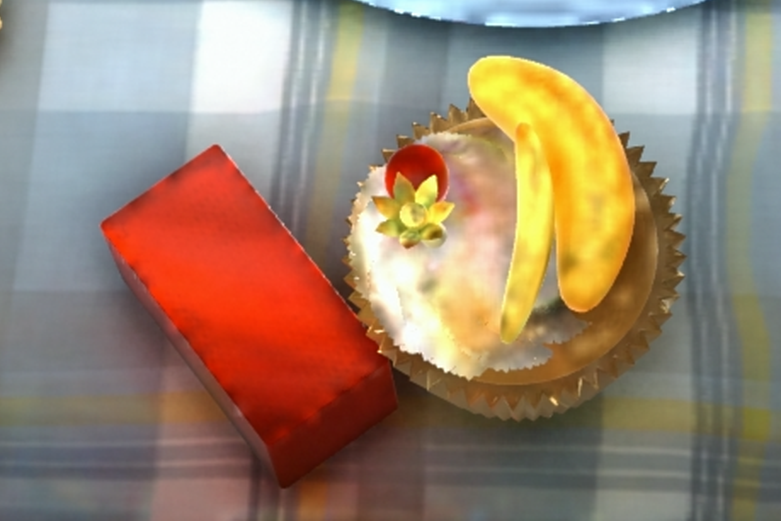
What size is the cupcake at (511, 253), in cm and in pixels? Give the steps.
True span ≈ 6.7 cm
Endpoints: (396, 369), (629, 136)
Span in the image = √((629 - 396)² + (369 - 136)²) = 330 px
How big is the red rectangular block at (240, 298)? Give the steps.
True span ≈ 6.5 cm
Endpoints: (154, 185), (349, 442)
Span in the image = √((349 - 154)² + (442 - 185)²) = 323 px
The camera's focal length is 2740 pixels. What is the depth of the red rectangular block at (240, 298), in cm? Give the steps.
Depth = focal length × true span / span in the image = 2740 × 6.5 / 323 = 55.1 cm
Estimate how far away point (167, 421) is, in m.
0.56
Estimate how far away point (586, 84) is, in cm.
58.9
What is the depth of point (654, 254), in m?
0.53
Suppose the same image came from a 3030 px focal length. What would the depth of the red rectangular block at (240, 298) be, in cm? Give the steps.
Depth = focal length × true span / span in the image = 3030 × 6.5 / 323 = 61.0 cm
